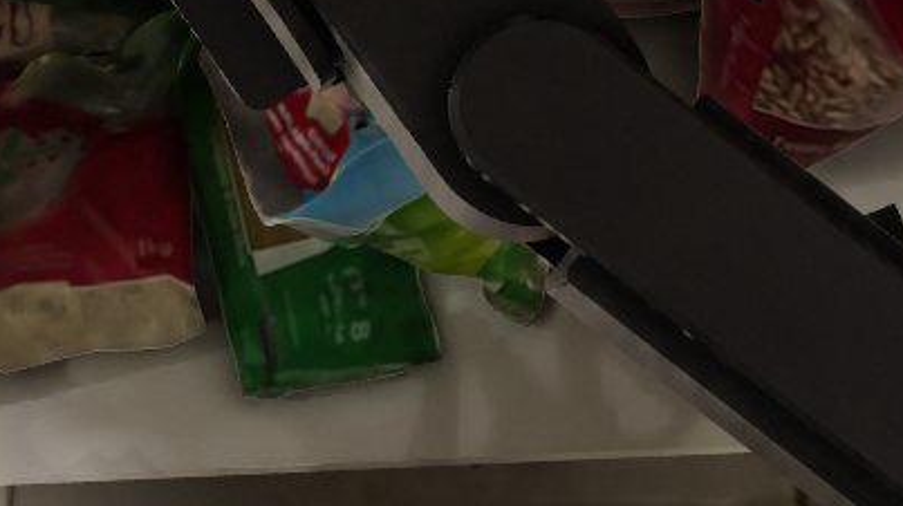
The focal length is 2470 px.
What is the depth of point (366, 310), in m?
1.046
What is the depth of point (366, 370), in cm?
104.1
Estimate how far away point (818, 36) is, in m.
1.003
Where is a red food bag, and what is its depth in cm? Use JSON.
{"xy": [61, 280], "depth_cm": 103.5}
